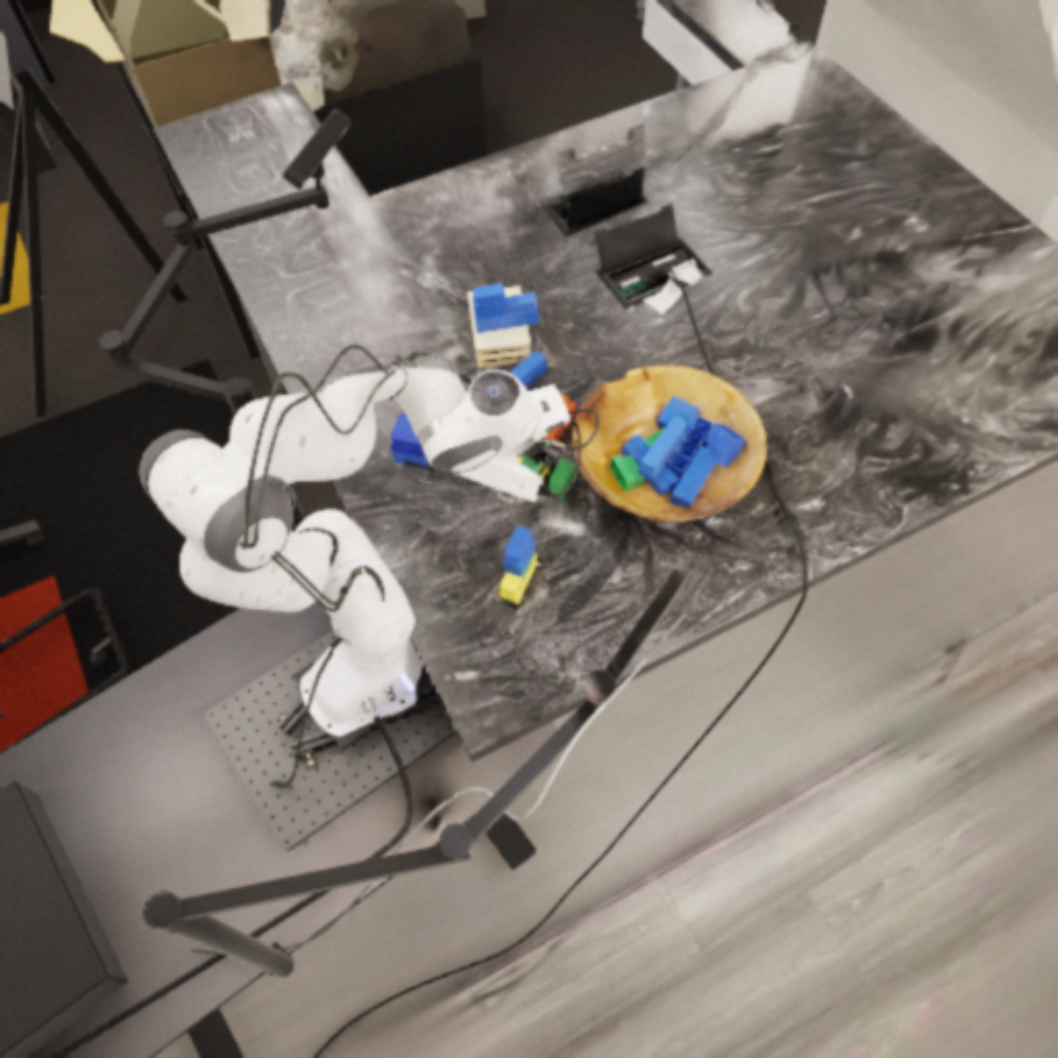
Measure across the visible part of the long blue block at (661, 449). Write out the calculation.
Real size ~ 13.5 cm
Edges: (642, 476), (683, 420)
Apparent size = sqrt((683 - 642)**2 + (476 - 420)**2) = 69 px
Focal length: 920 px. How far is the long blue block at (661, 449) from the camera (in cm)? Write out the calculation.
Depth = focal length * real size / apparent size = 920 * 13.5 / 69 = 180.0 cm
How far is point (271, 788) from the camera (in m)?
1.605
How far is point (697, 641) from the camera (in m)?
1.584
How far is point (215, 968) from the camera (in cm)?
147.1
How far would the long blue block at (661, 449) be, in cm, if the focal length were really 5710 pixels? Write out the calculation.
Depth = focal length * real size / apparent size = 5710 * 13.5 / 69 = 1117.2 cm
